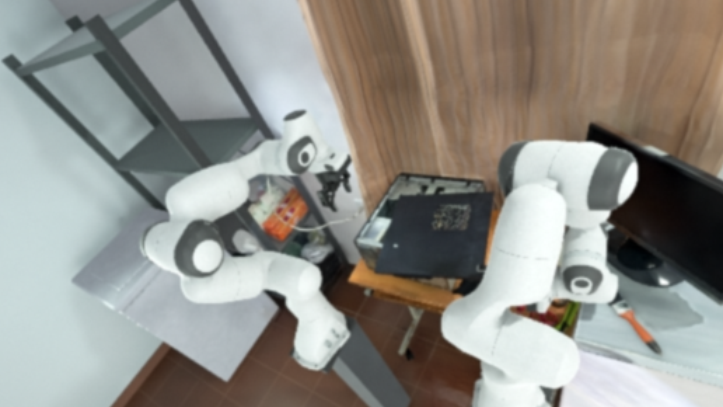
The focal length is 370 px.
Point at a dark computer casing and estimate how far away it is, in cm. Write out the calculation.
Location: (451, 261)
Endpoints: (387, 233), (488, 235)
Size in pixels = sqrt((488 - 387)^2 + (235 - 233)^2) = 101 px
Actual size: about 36.1 cm
Distance = focal length * actual size / size in pixels = 370 * 36.1 / 101 = 132.2 cm
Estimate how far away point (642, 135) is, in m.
1.000
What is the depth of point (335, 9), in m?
1.110
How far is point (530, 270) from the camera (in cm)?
60.9
